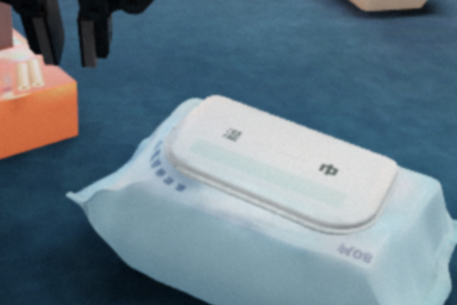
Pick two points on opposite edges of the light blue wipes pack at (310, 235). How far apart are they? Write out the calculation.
True size ~ 17.5 cm
Endpoints: (131, 157), (447, 296)
Apparent size = sqrt((447 - 131)**2 + (296 - 157)**2) = 345 px
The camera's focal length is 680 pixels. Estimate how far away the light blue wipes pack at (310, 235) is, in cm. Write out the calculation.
Depth = focal length * true size / apparent size = 680 * 17.5 / 345 = 34.5 cm
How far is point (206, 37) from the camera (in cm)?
65.2
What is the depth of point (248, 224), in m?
0.31
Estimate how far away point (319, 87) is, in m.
0.58
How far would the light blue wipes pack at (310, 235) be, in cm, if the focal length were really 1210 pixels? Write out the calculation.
Depth = focal length * true size / apparent size = 1210 * 17.5 / 345 = 61.4 cm
